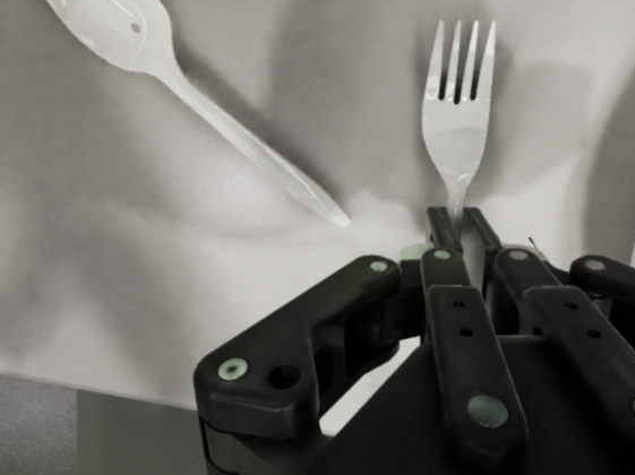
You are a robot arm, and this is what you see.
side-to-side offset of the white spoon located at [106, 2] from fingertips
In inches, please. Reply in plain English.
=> The off-center distance of the white spoon located at [106, 2] from the gripper centerline is 4.9 inches left.
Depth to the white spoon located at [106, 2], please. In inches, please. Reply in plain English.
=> The depth of the white spoon located at [106, 2] is 6.1 inches.
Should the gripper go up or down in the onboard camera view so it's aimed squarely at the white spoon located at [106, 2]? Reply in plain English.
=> To line up on the white spoon located at [106, 2], the camera view shows the gripper should go up.
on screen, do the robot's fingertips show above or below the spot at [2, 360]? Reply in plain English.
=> The robot's fingertips appear above the spot at [2, 360] in the frame.
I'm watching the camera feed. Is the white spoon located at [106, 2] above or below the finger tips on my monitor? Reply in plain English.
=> The white spoon located at [106, 2] appears above the finger tips in the frame.
